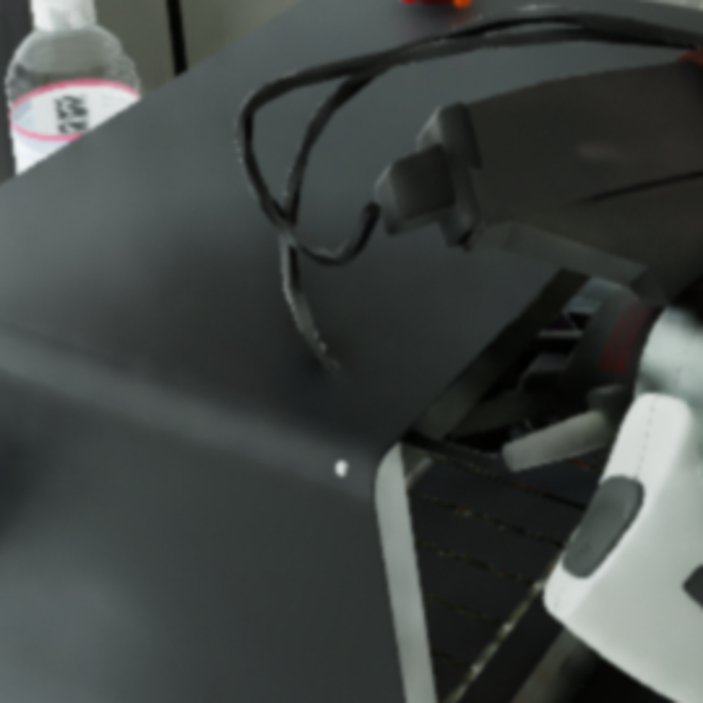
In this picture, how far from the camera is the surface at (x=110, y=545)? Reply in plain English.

In this image, the depth of the surface at (x=110, y=545) is roughly 53.0 cm.

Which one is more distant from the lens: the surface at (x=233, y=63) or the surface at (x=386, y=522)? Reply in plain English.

Comparing the surface at (x=233, y=63) with the surface at (x=386, y=522), the object at greater depth is the surface at (x=233, y=63).

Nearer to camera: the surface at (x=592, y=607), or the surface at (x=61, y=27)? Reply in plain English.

Checking the surface at (x=592, y=607) against the surface at (x=61, y=27), the one with less depth is the surface at (x=592, y=607).

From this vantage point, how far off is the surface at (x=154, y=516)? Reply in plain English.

The estimated depth of the surface at (x=154, y=516) from the camera is 51.0 cm.

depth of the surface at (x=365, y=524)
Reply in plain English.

From where the picture was taken, the surface at (x=365, y=524) is about 46.2 cm away.

